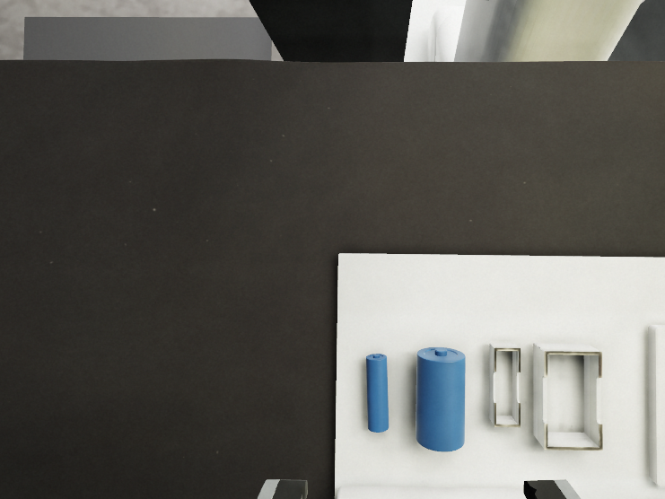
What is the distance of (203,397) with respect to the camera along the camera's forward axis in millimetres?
328

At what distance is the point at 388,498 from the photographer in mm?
297

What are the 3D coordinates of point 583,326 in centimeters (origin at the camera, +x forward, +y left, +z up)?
(28.6, -18.2, -5.5)

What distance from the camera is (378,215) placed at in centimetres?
30.6

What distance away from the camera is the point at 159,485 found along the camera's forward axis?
1.102ft

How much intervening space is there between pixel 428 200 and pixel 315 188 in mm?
85

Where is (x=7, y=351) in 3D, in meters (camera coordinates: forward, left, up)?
(0.344, 0.237, -0.073)

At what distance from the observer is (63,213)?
333 mm

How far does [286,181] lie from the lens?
31.2 centimetres

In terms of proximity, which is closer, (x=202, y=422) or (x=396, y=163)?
(x=396, y=163)

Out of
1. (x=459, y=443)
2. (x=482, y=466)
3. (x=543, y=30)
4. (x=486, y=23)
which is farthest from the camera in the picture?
(x=486, y=23)

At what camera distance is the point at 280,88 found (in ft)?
1.013

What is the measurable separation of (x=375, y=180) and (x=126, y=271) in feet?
0.649

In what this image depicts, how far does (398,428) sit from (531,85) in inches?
10.66

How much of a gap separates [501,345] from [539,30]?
268 millimetres

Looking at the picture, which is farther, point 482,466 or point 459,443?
point 482,466

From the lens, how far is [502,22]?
0.340m
